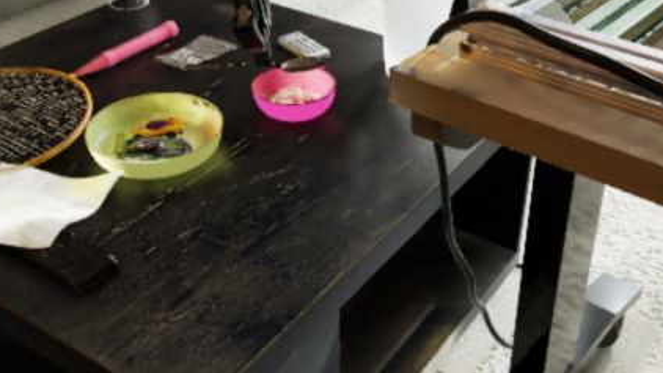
closest between the black remote located at column 58, row 265 and the pink bowl located at column 271, row 81	black remote
extra depth of the spot at column 21, row 129 over the spot at column 90, row 287 (m)	0.283
the white rumpled sheet located at column 11, row 189 observed depth (m)	1.048
dist the spot at column 517, row 247 to the black remote located at column 58, row 265 (m)	0.840
